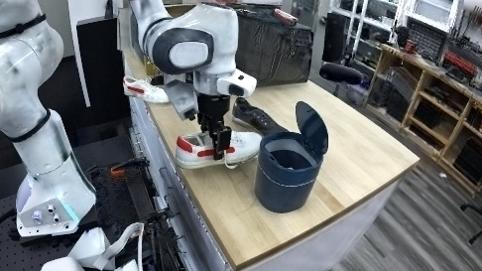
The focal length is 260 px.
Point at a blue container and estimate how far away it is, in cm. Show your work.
Pixel: (273, 198)
Opposite edges: (253, 181), (307, 199)
Span in the image = sqrt((307 - 253)^2 + (199 - 181)^2) = 57 px
Real span: about 13.3 cm
Distance = focal length * real span / span in the image = 260 * 13.3 / 57 = 60.7 cm
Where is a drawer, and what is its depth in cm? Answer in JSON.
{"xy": [194, 221], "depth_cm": 67.2}
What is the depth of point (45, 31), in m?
0.30
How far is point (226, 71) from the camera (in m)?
0.48
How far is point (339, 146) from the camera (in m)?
0.81
